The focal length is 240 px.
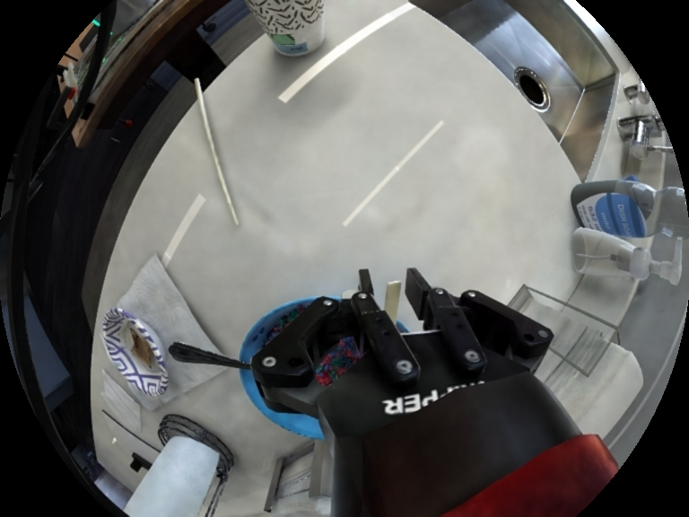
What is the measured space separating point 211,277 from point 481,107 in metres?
0.386

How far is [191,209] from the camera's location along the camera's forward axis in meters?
0.238

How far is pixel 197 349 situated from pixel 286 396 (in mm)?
151

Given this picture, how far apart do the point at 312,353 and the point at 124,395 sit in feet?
1.814

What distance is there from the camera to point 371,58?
8.24 inches

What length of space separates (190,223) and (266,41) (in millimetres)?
251

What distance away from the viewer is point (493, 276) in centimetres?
25.0

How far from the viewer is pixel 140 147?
1.010 meters

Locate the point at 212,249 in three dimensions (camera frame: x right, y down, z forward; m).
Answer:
(-0.152, -0.010, 0.246)

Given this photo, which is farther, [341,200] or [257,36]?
[257,36]

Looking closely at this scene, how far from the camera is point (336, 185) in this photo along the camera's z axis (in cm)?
23.5

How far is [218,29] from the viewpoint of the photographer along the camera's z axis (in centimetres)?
88.2

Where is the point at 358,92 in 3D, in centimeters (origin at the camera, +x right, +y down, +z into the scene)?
(1.5, -18.2, 21.7)

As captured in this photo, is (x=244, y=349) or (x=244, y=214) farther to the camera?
(x=244, y=214)

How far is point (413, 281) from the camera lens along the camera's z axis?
0.153 metres

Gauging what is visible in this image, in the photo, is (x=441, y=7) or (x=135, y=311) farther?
(x=441, y=7)

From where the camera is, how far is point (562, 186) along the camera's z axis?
23.0 cm
